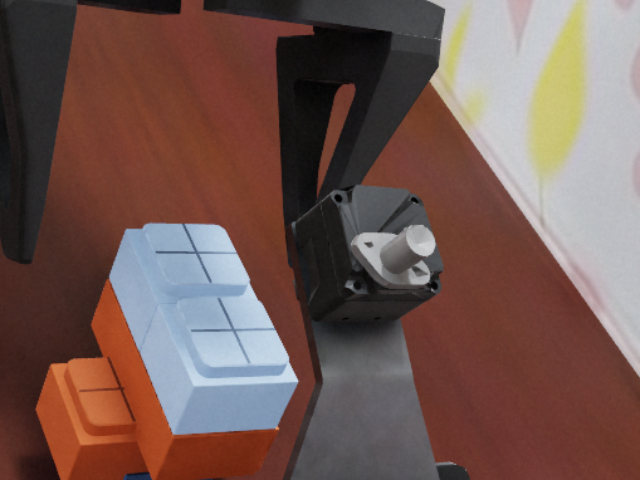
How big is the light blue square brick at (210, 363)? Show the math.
Real size: about 4.2 cm
Edges: (145, 368), (289, 359)
Apparent size = sqrt((289 - 145)^2 + (368 - 359)^2) = 144 px
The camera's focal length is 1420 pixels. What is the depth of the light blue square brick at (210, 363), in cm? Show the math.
Distance = focal length * real size / apparent size = 1420 * 4.2 / 144 = 41.4 cm
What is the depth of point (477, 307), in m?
0.585
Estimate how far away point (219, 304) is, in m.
0.395
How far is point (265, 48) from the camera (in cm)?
68.5
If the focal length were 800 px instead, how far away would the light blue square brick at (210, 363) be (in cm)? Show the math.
Distance = focal length * real size / apparent size = 800 * 4.2 / 144 = 23.3 cm
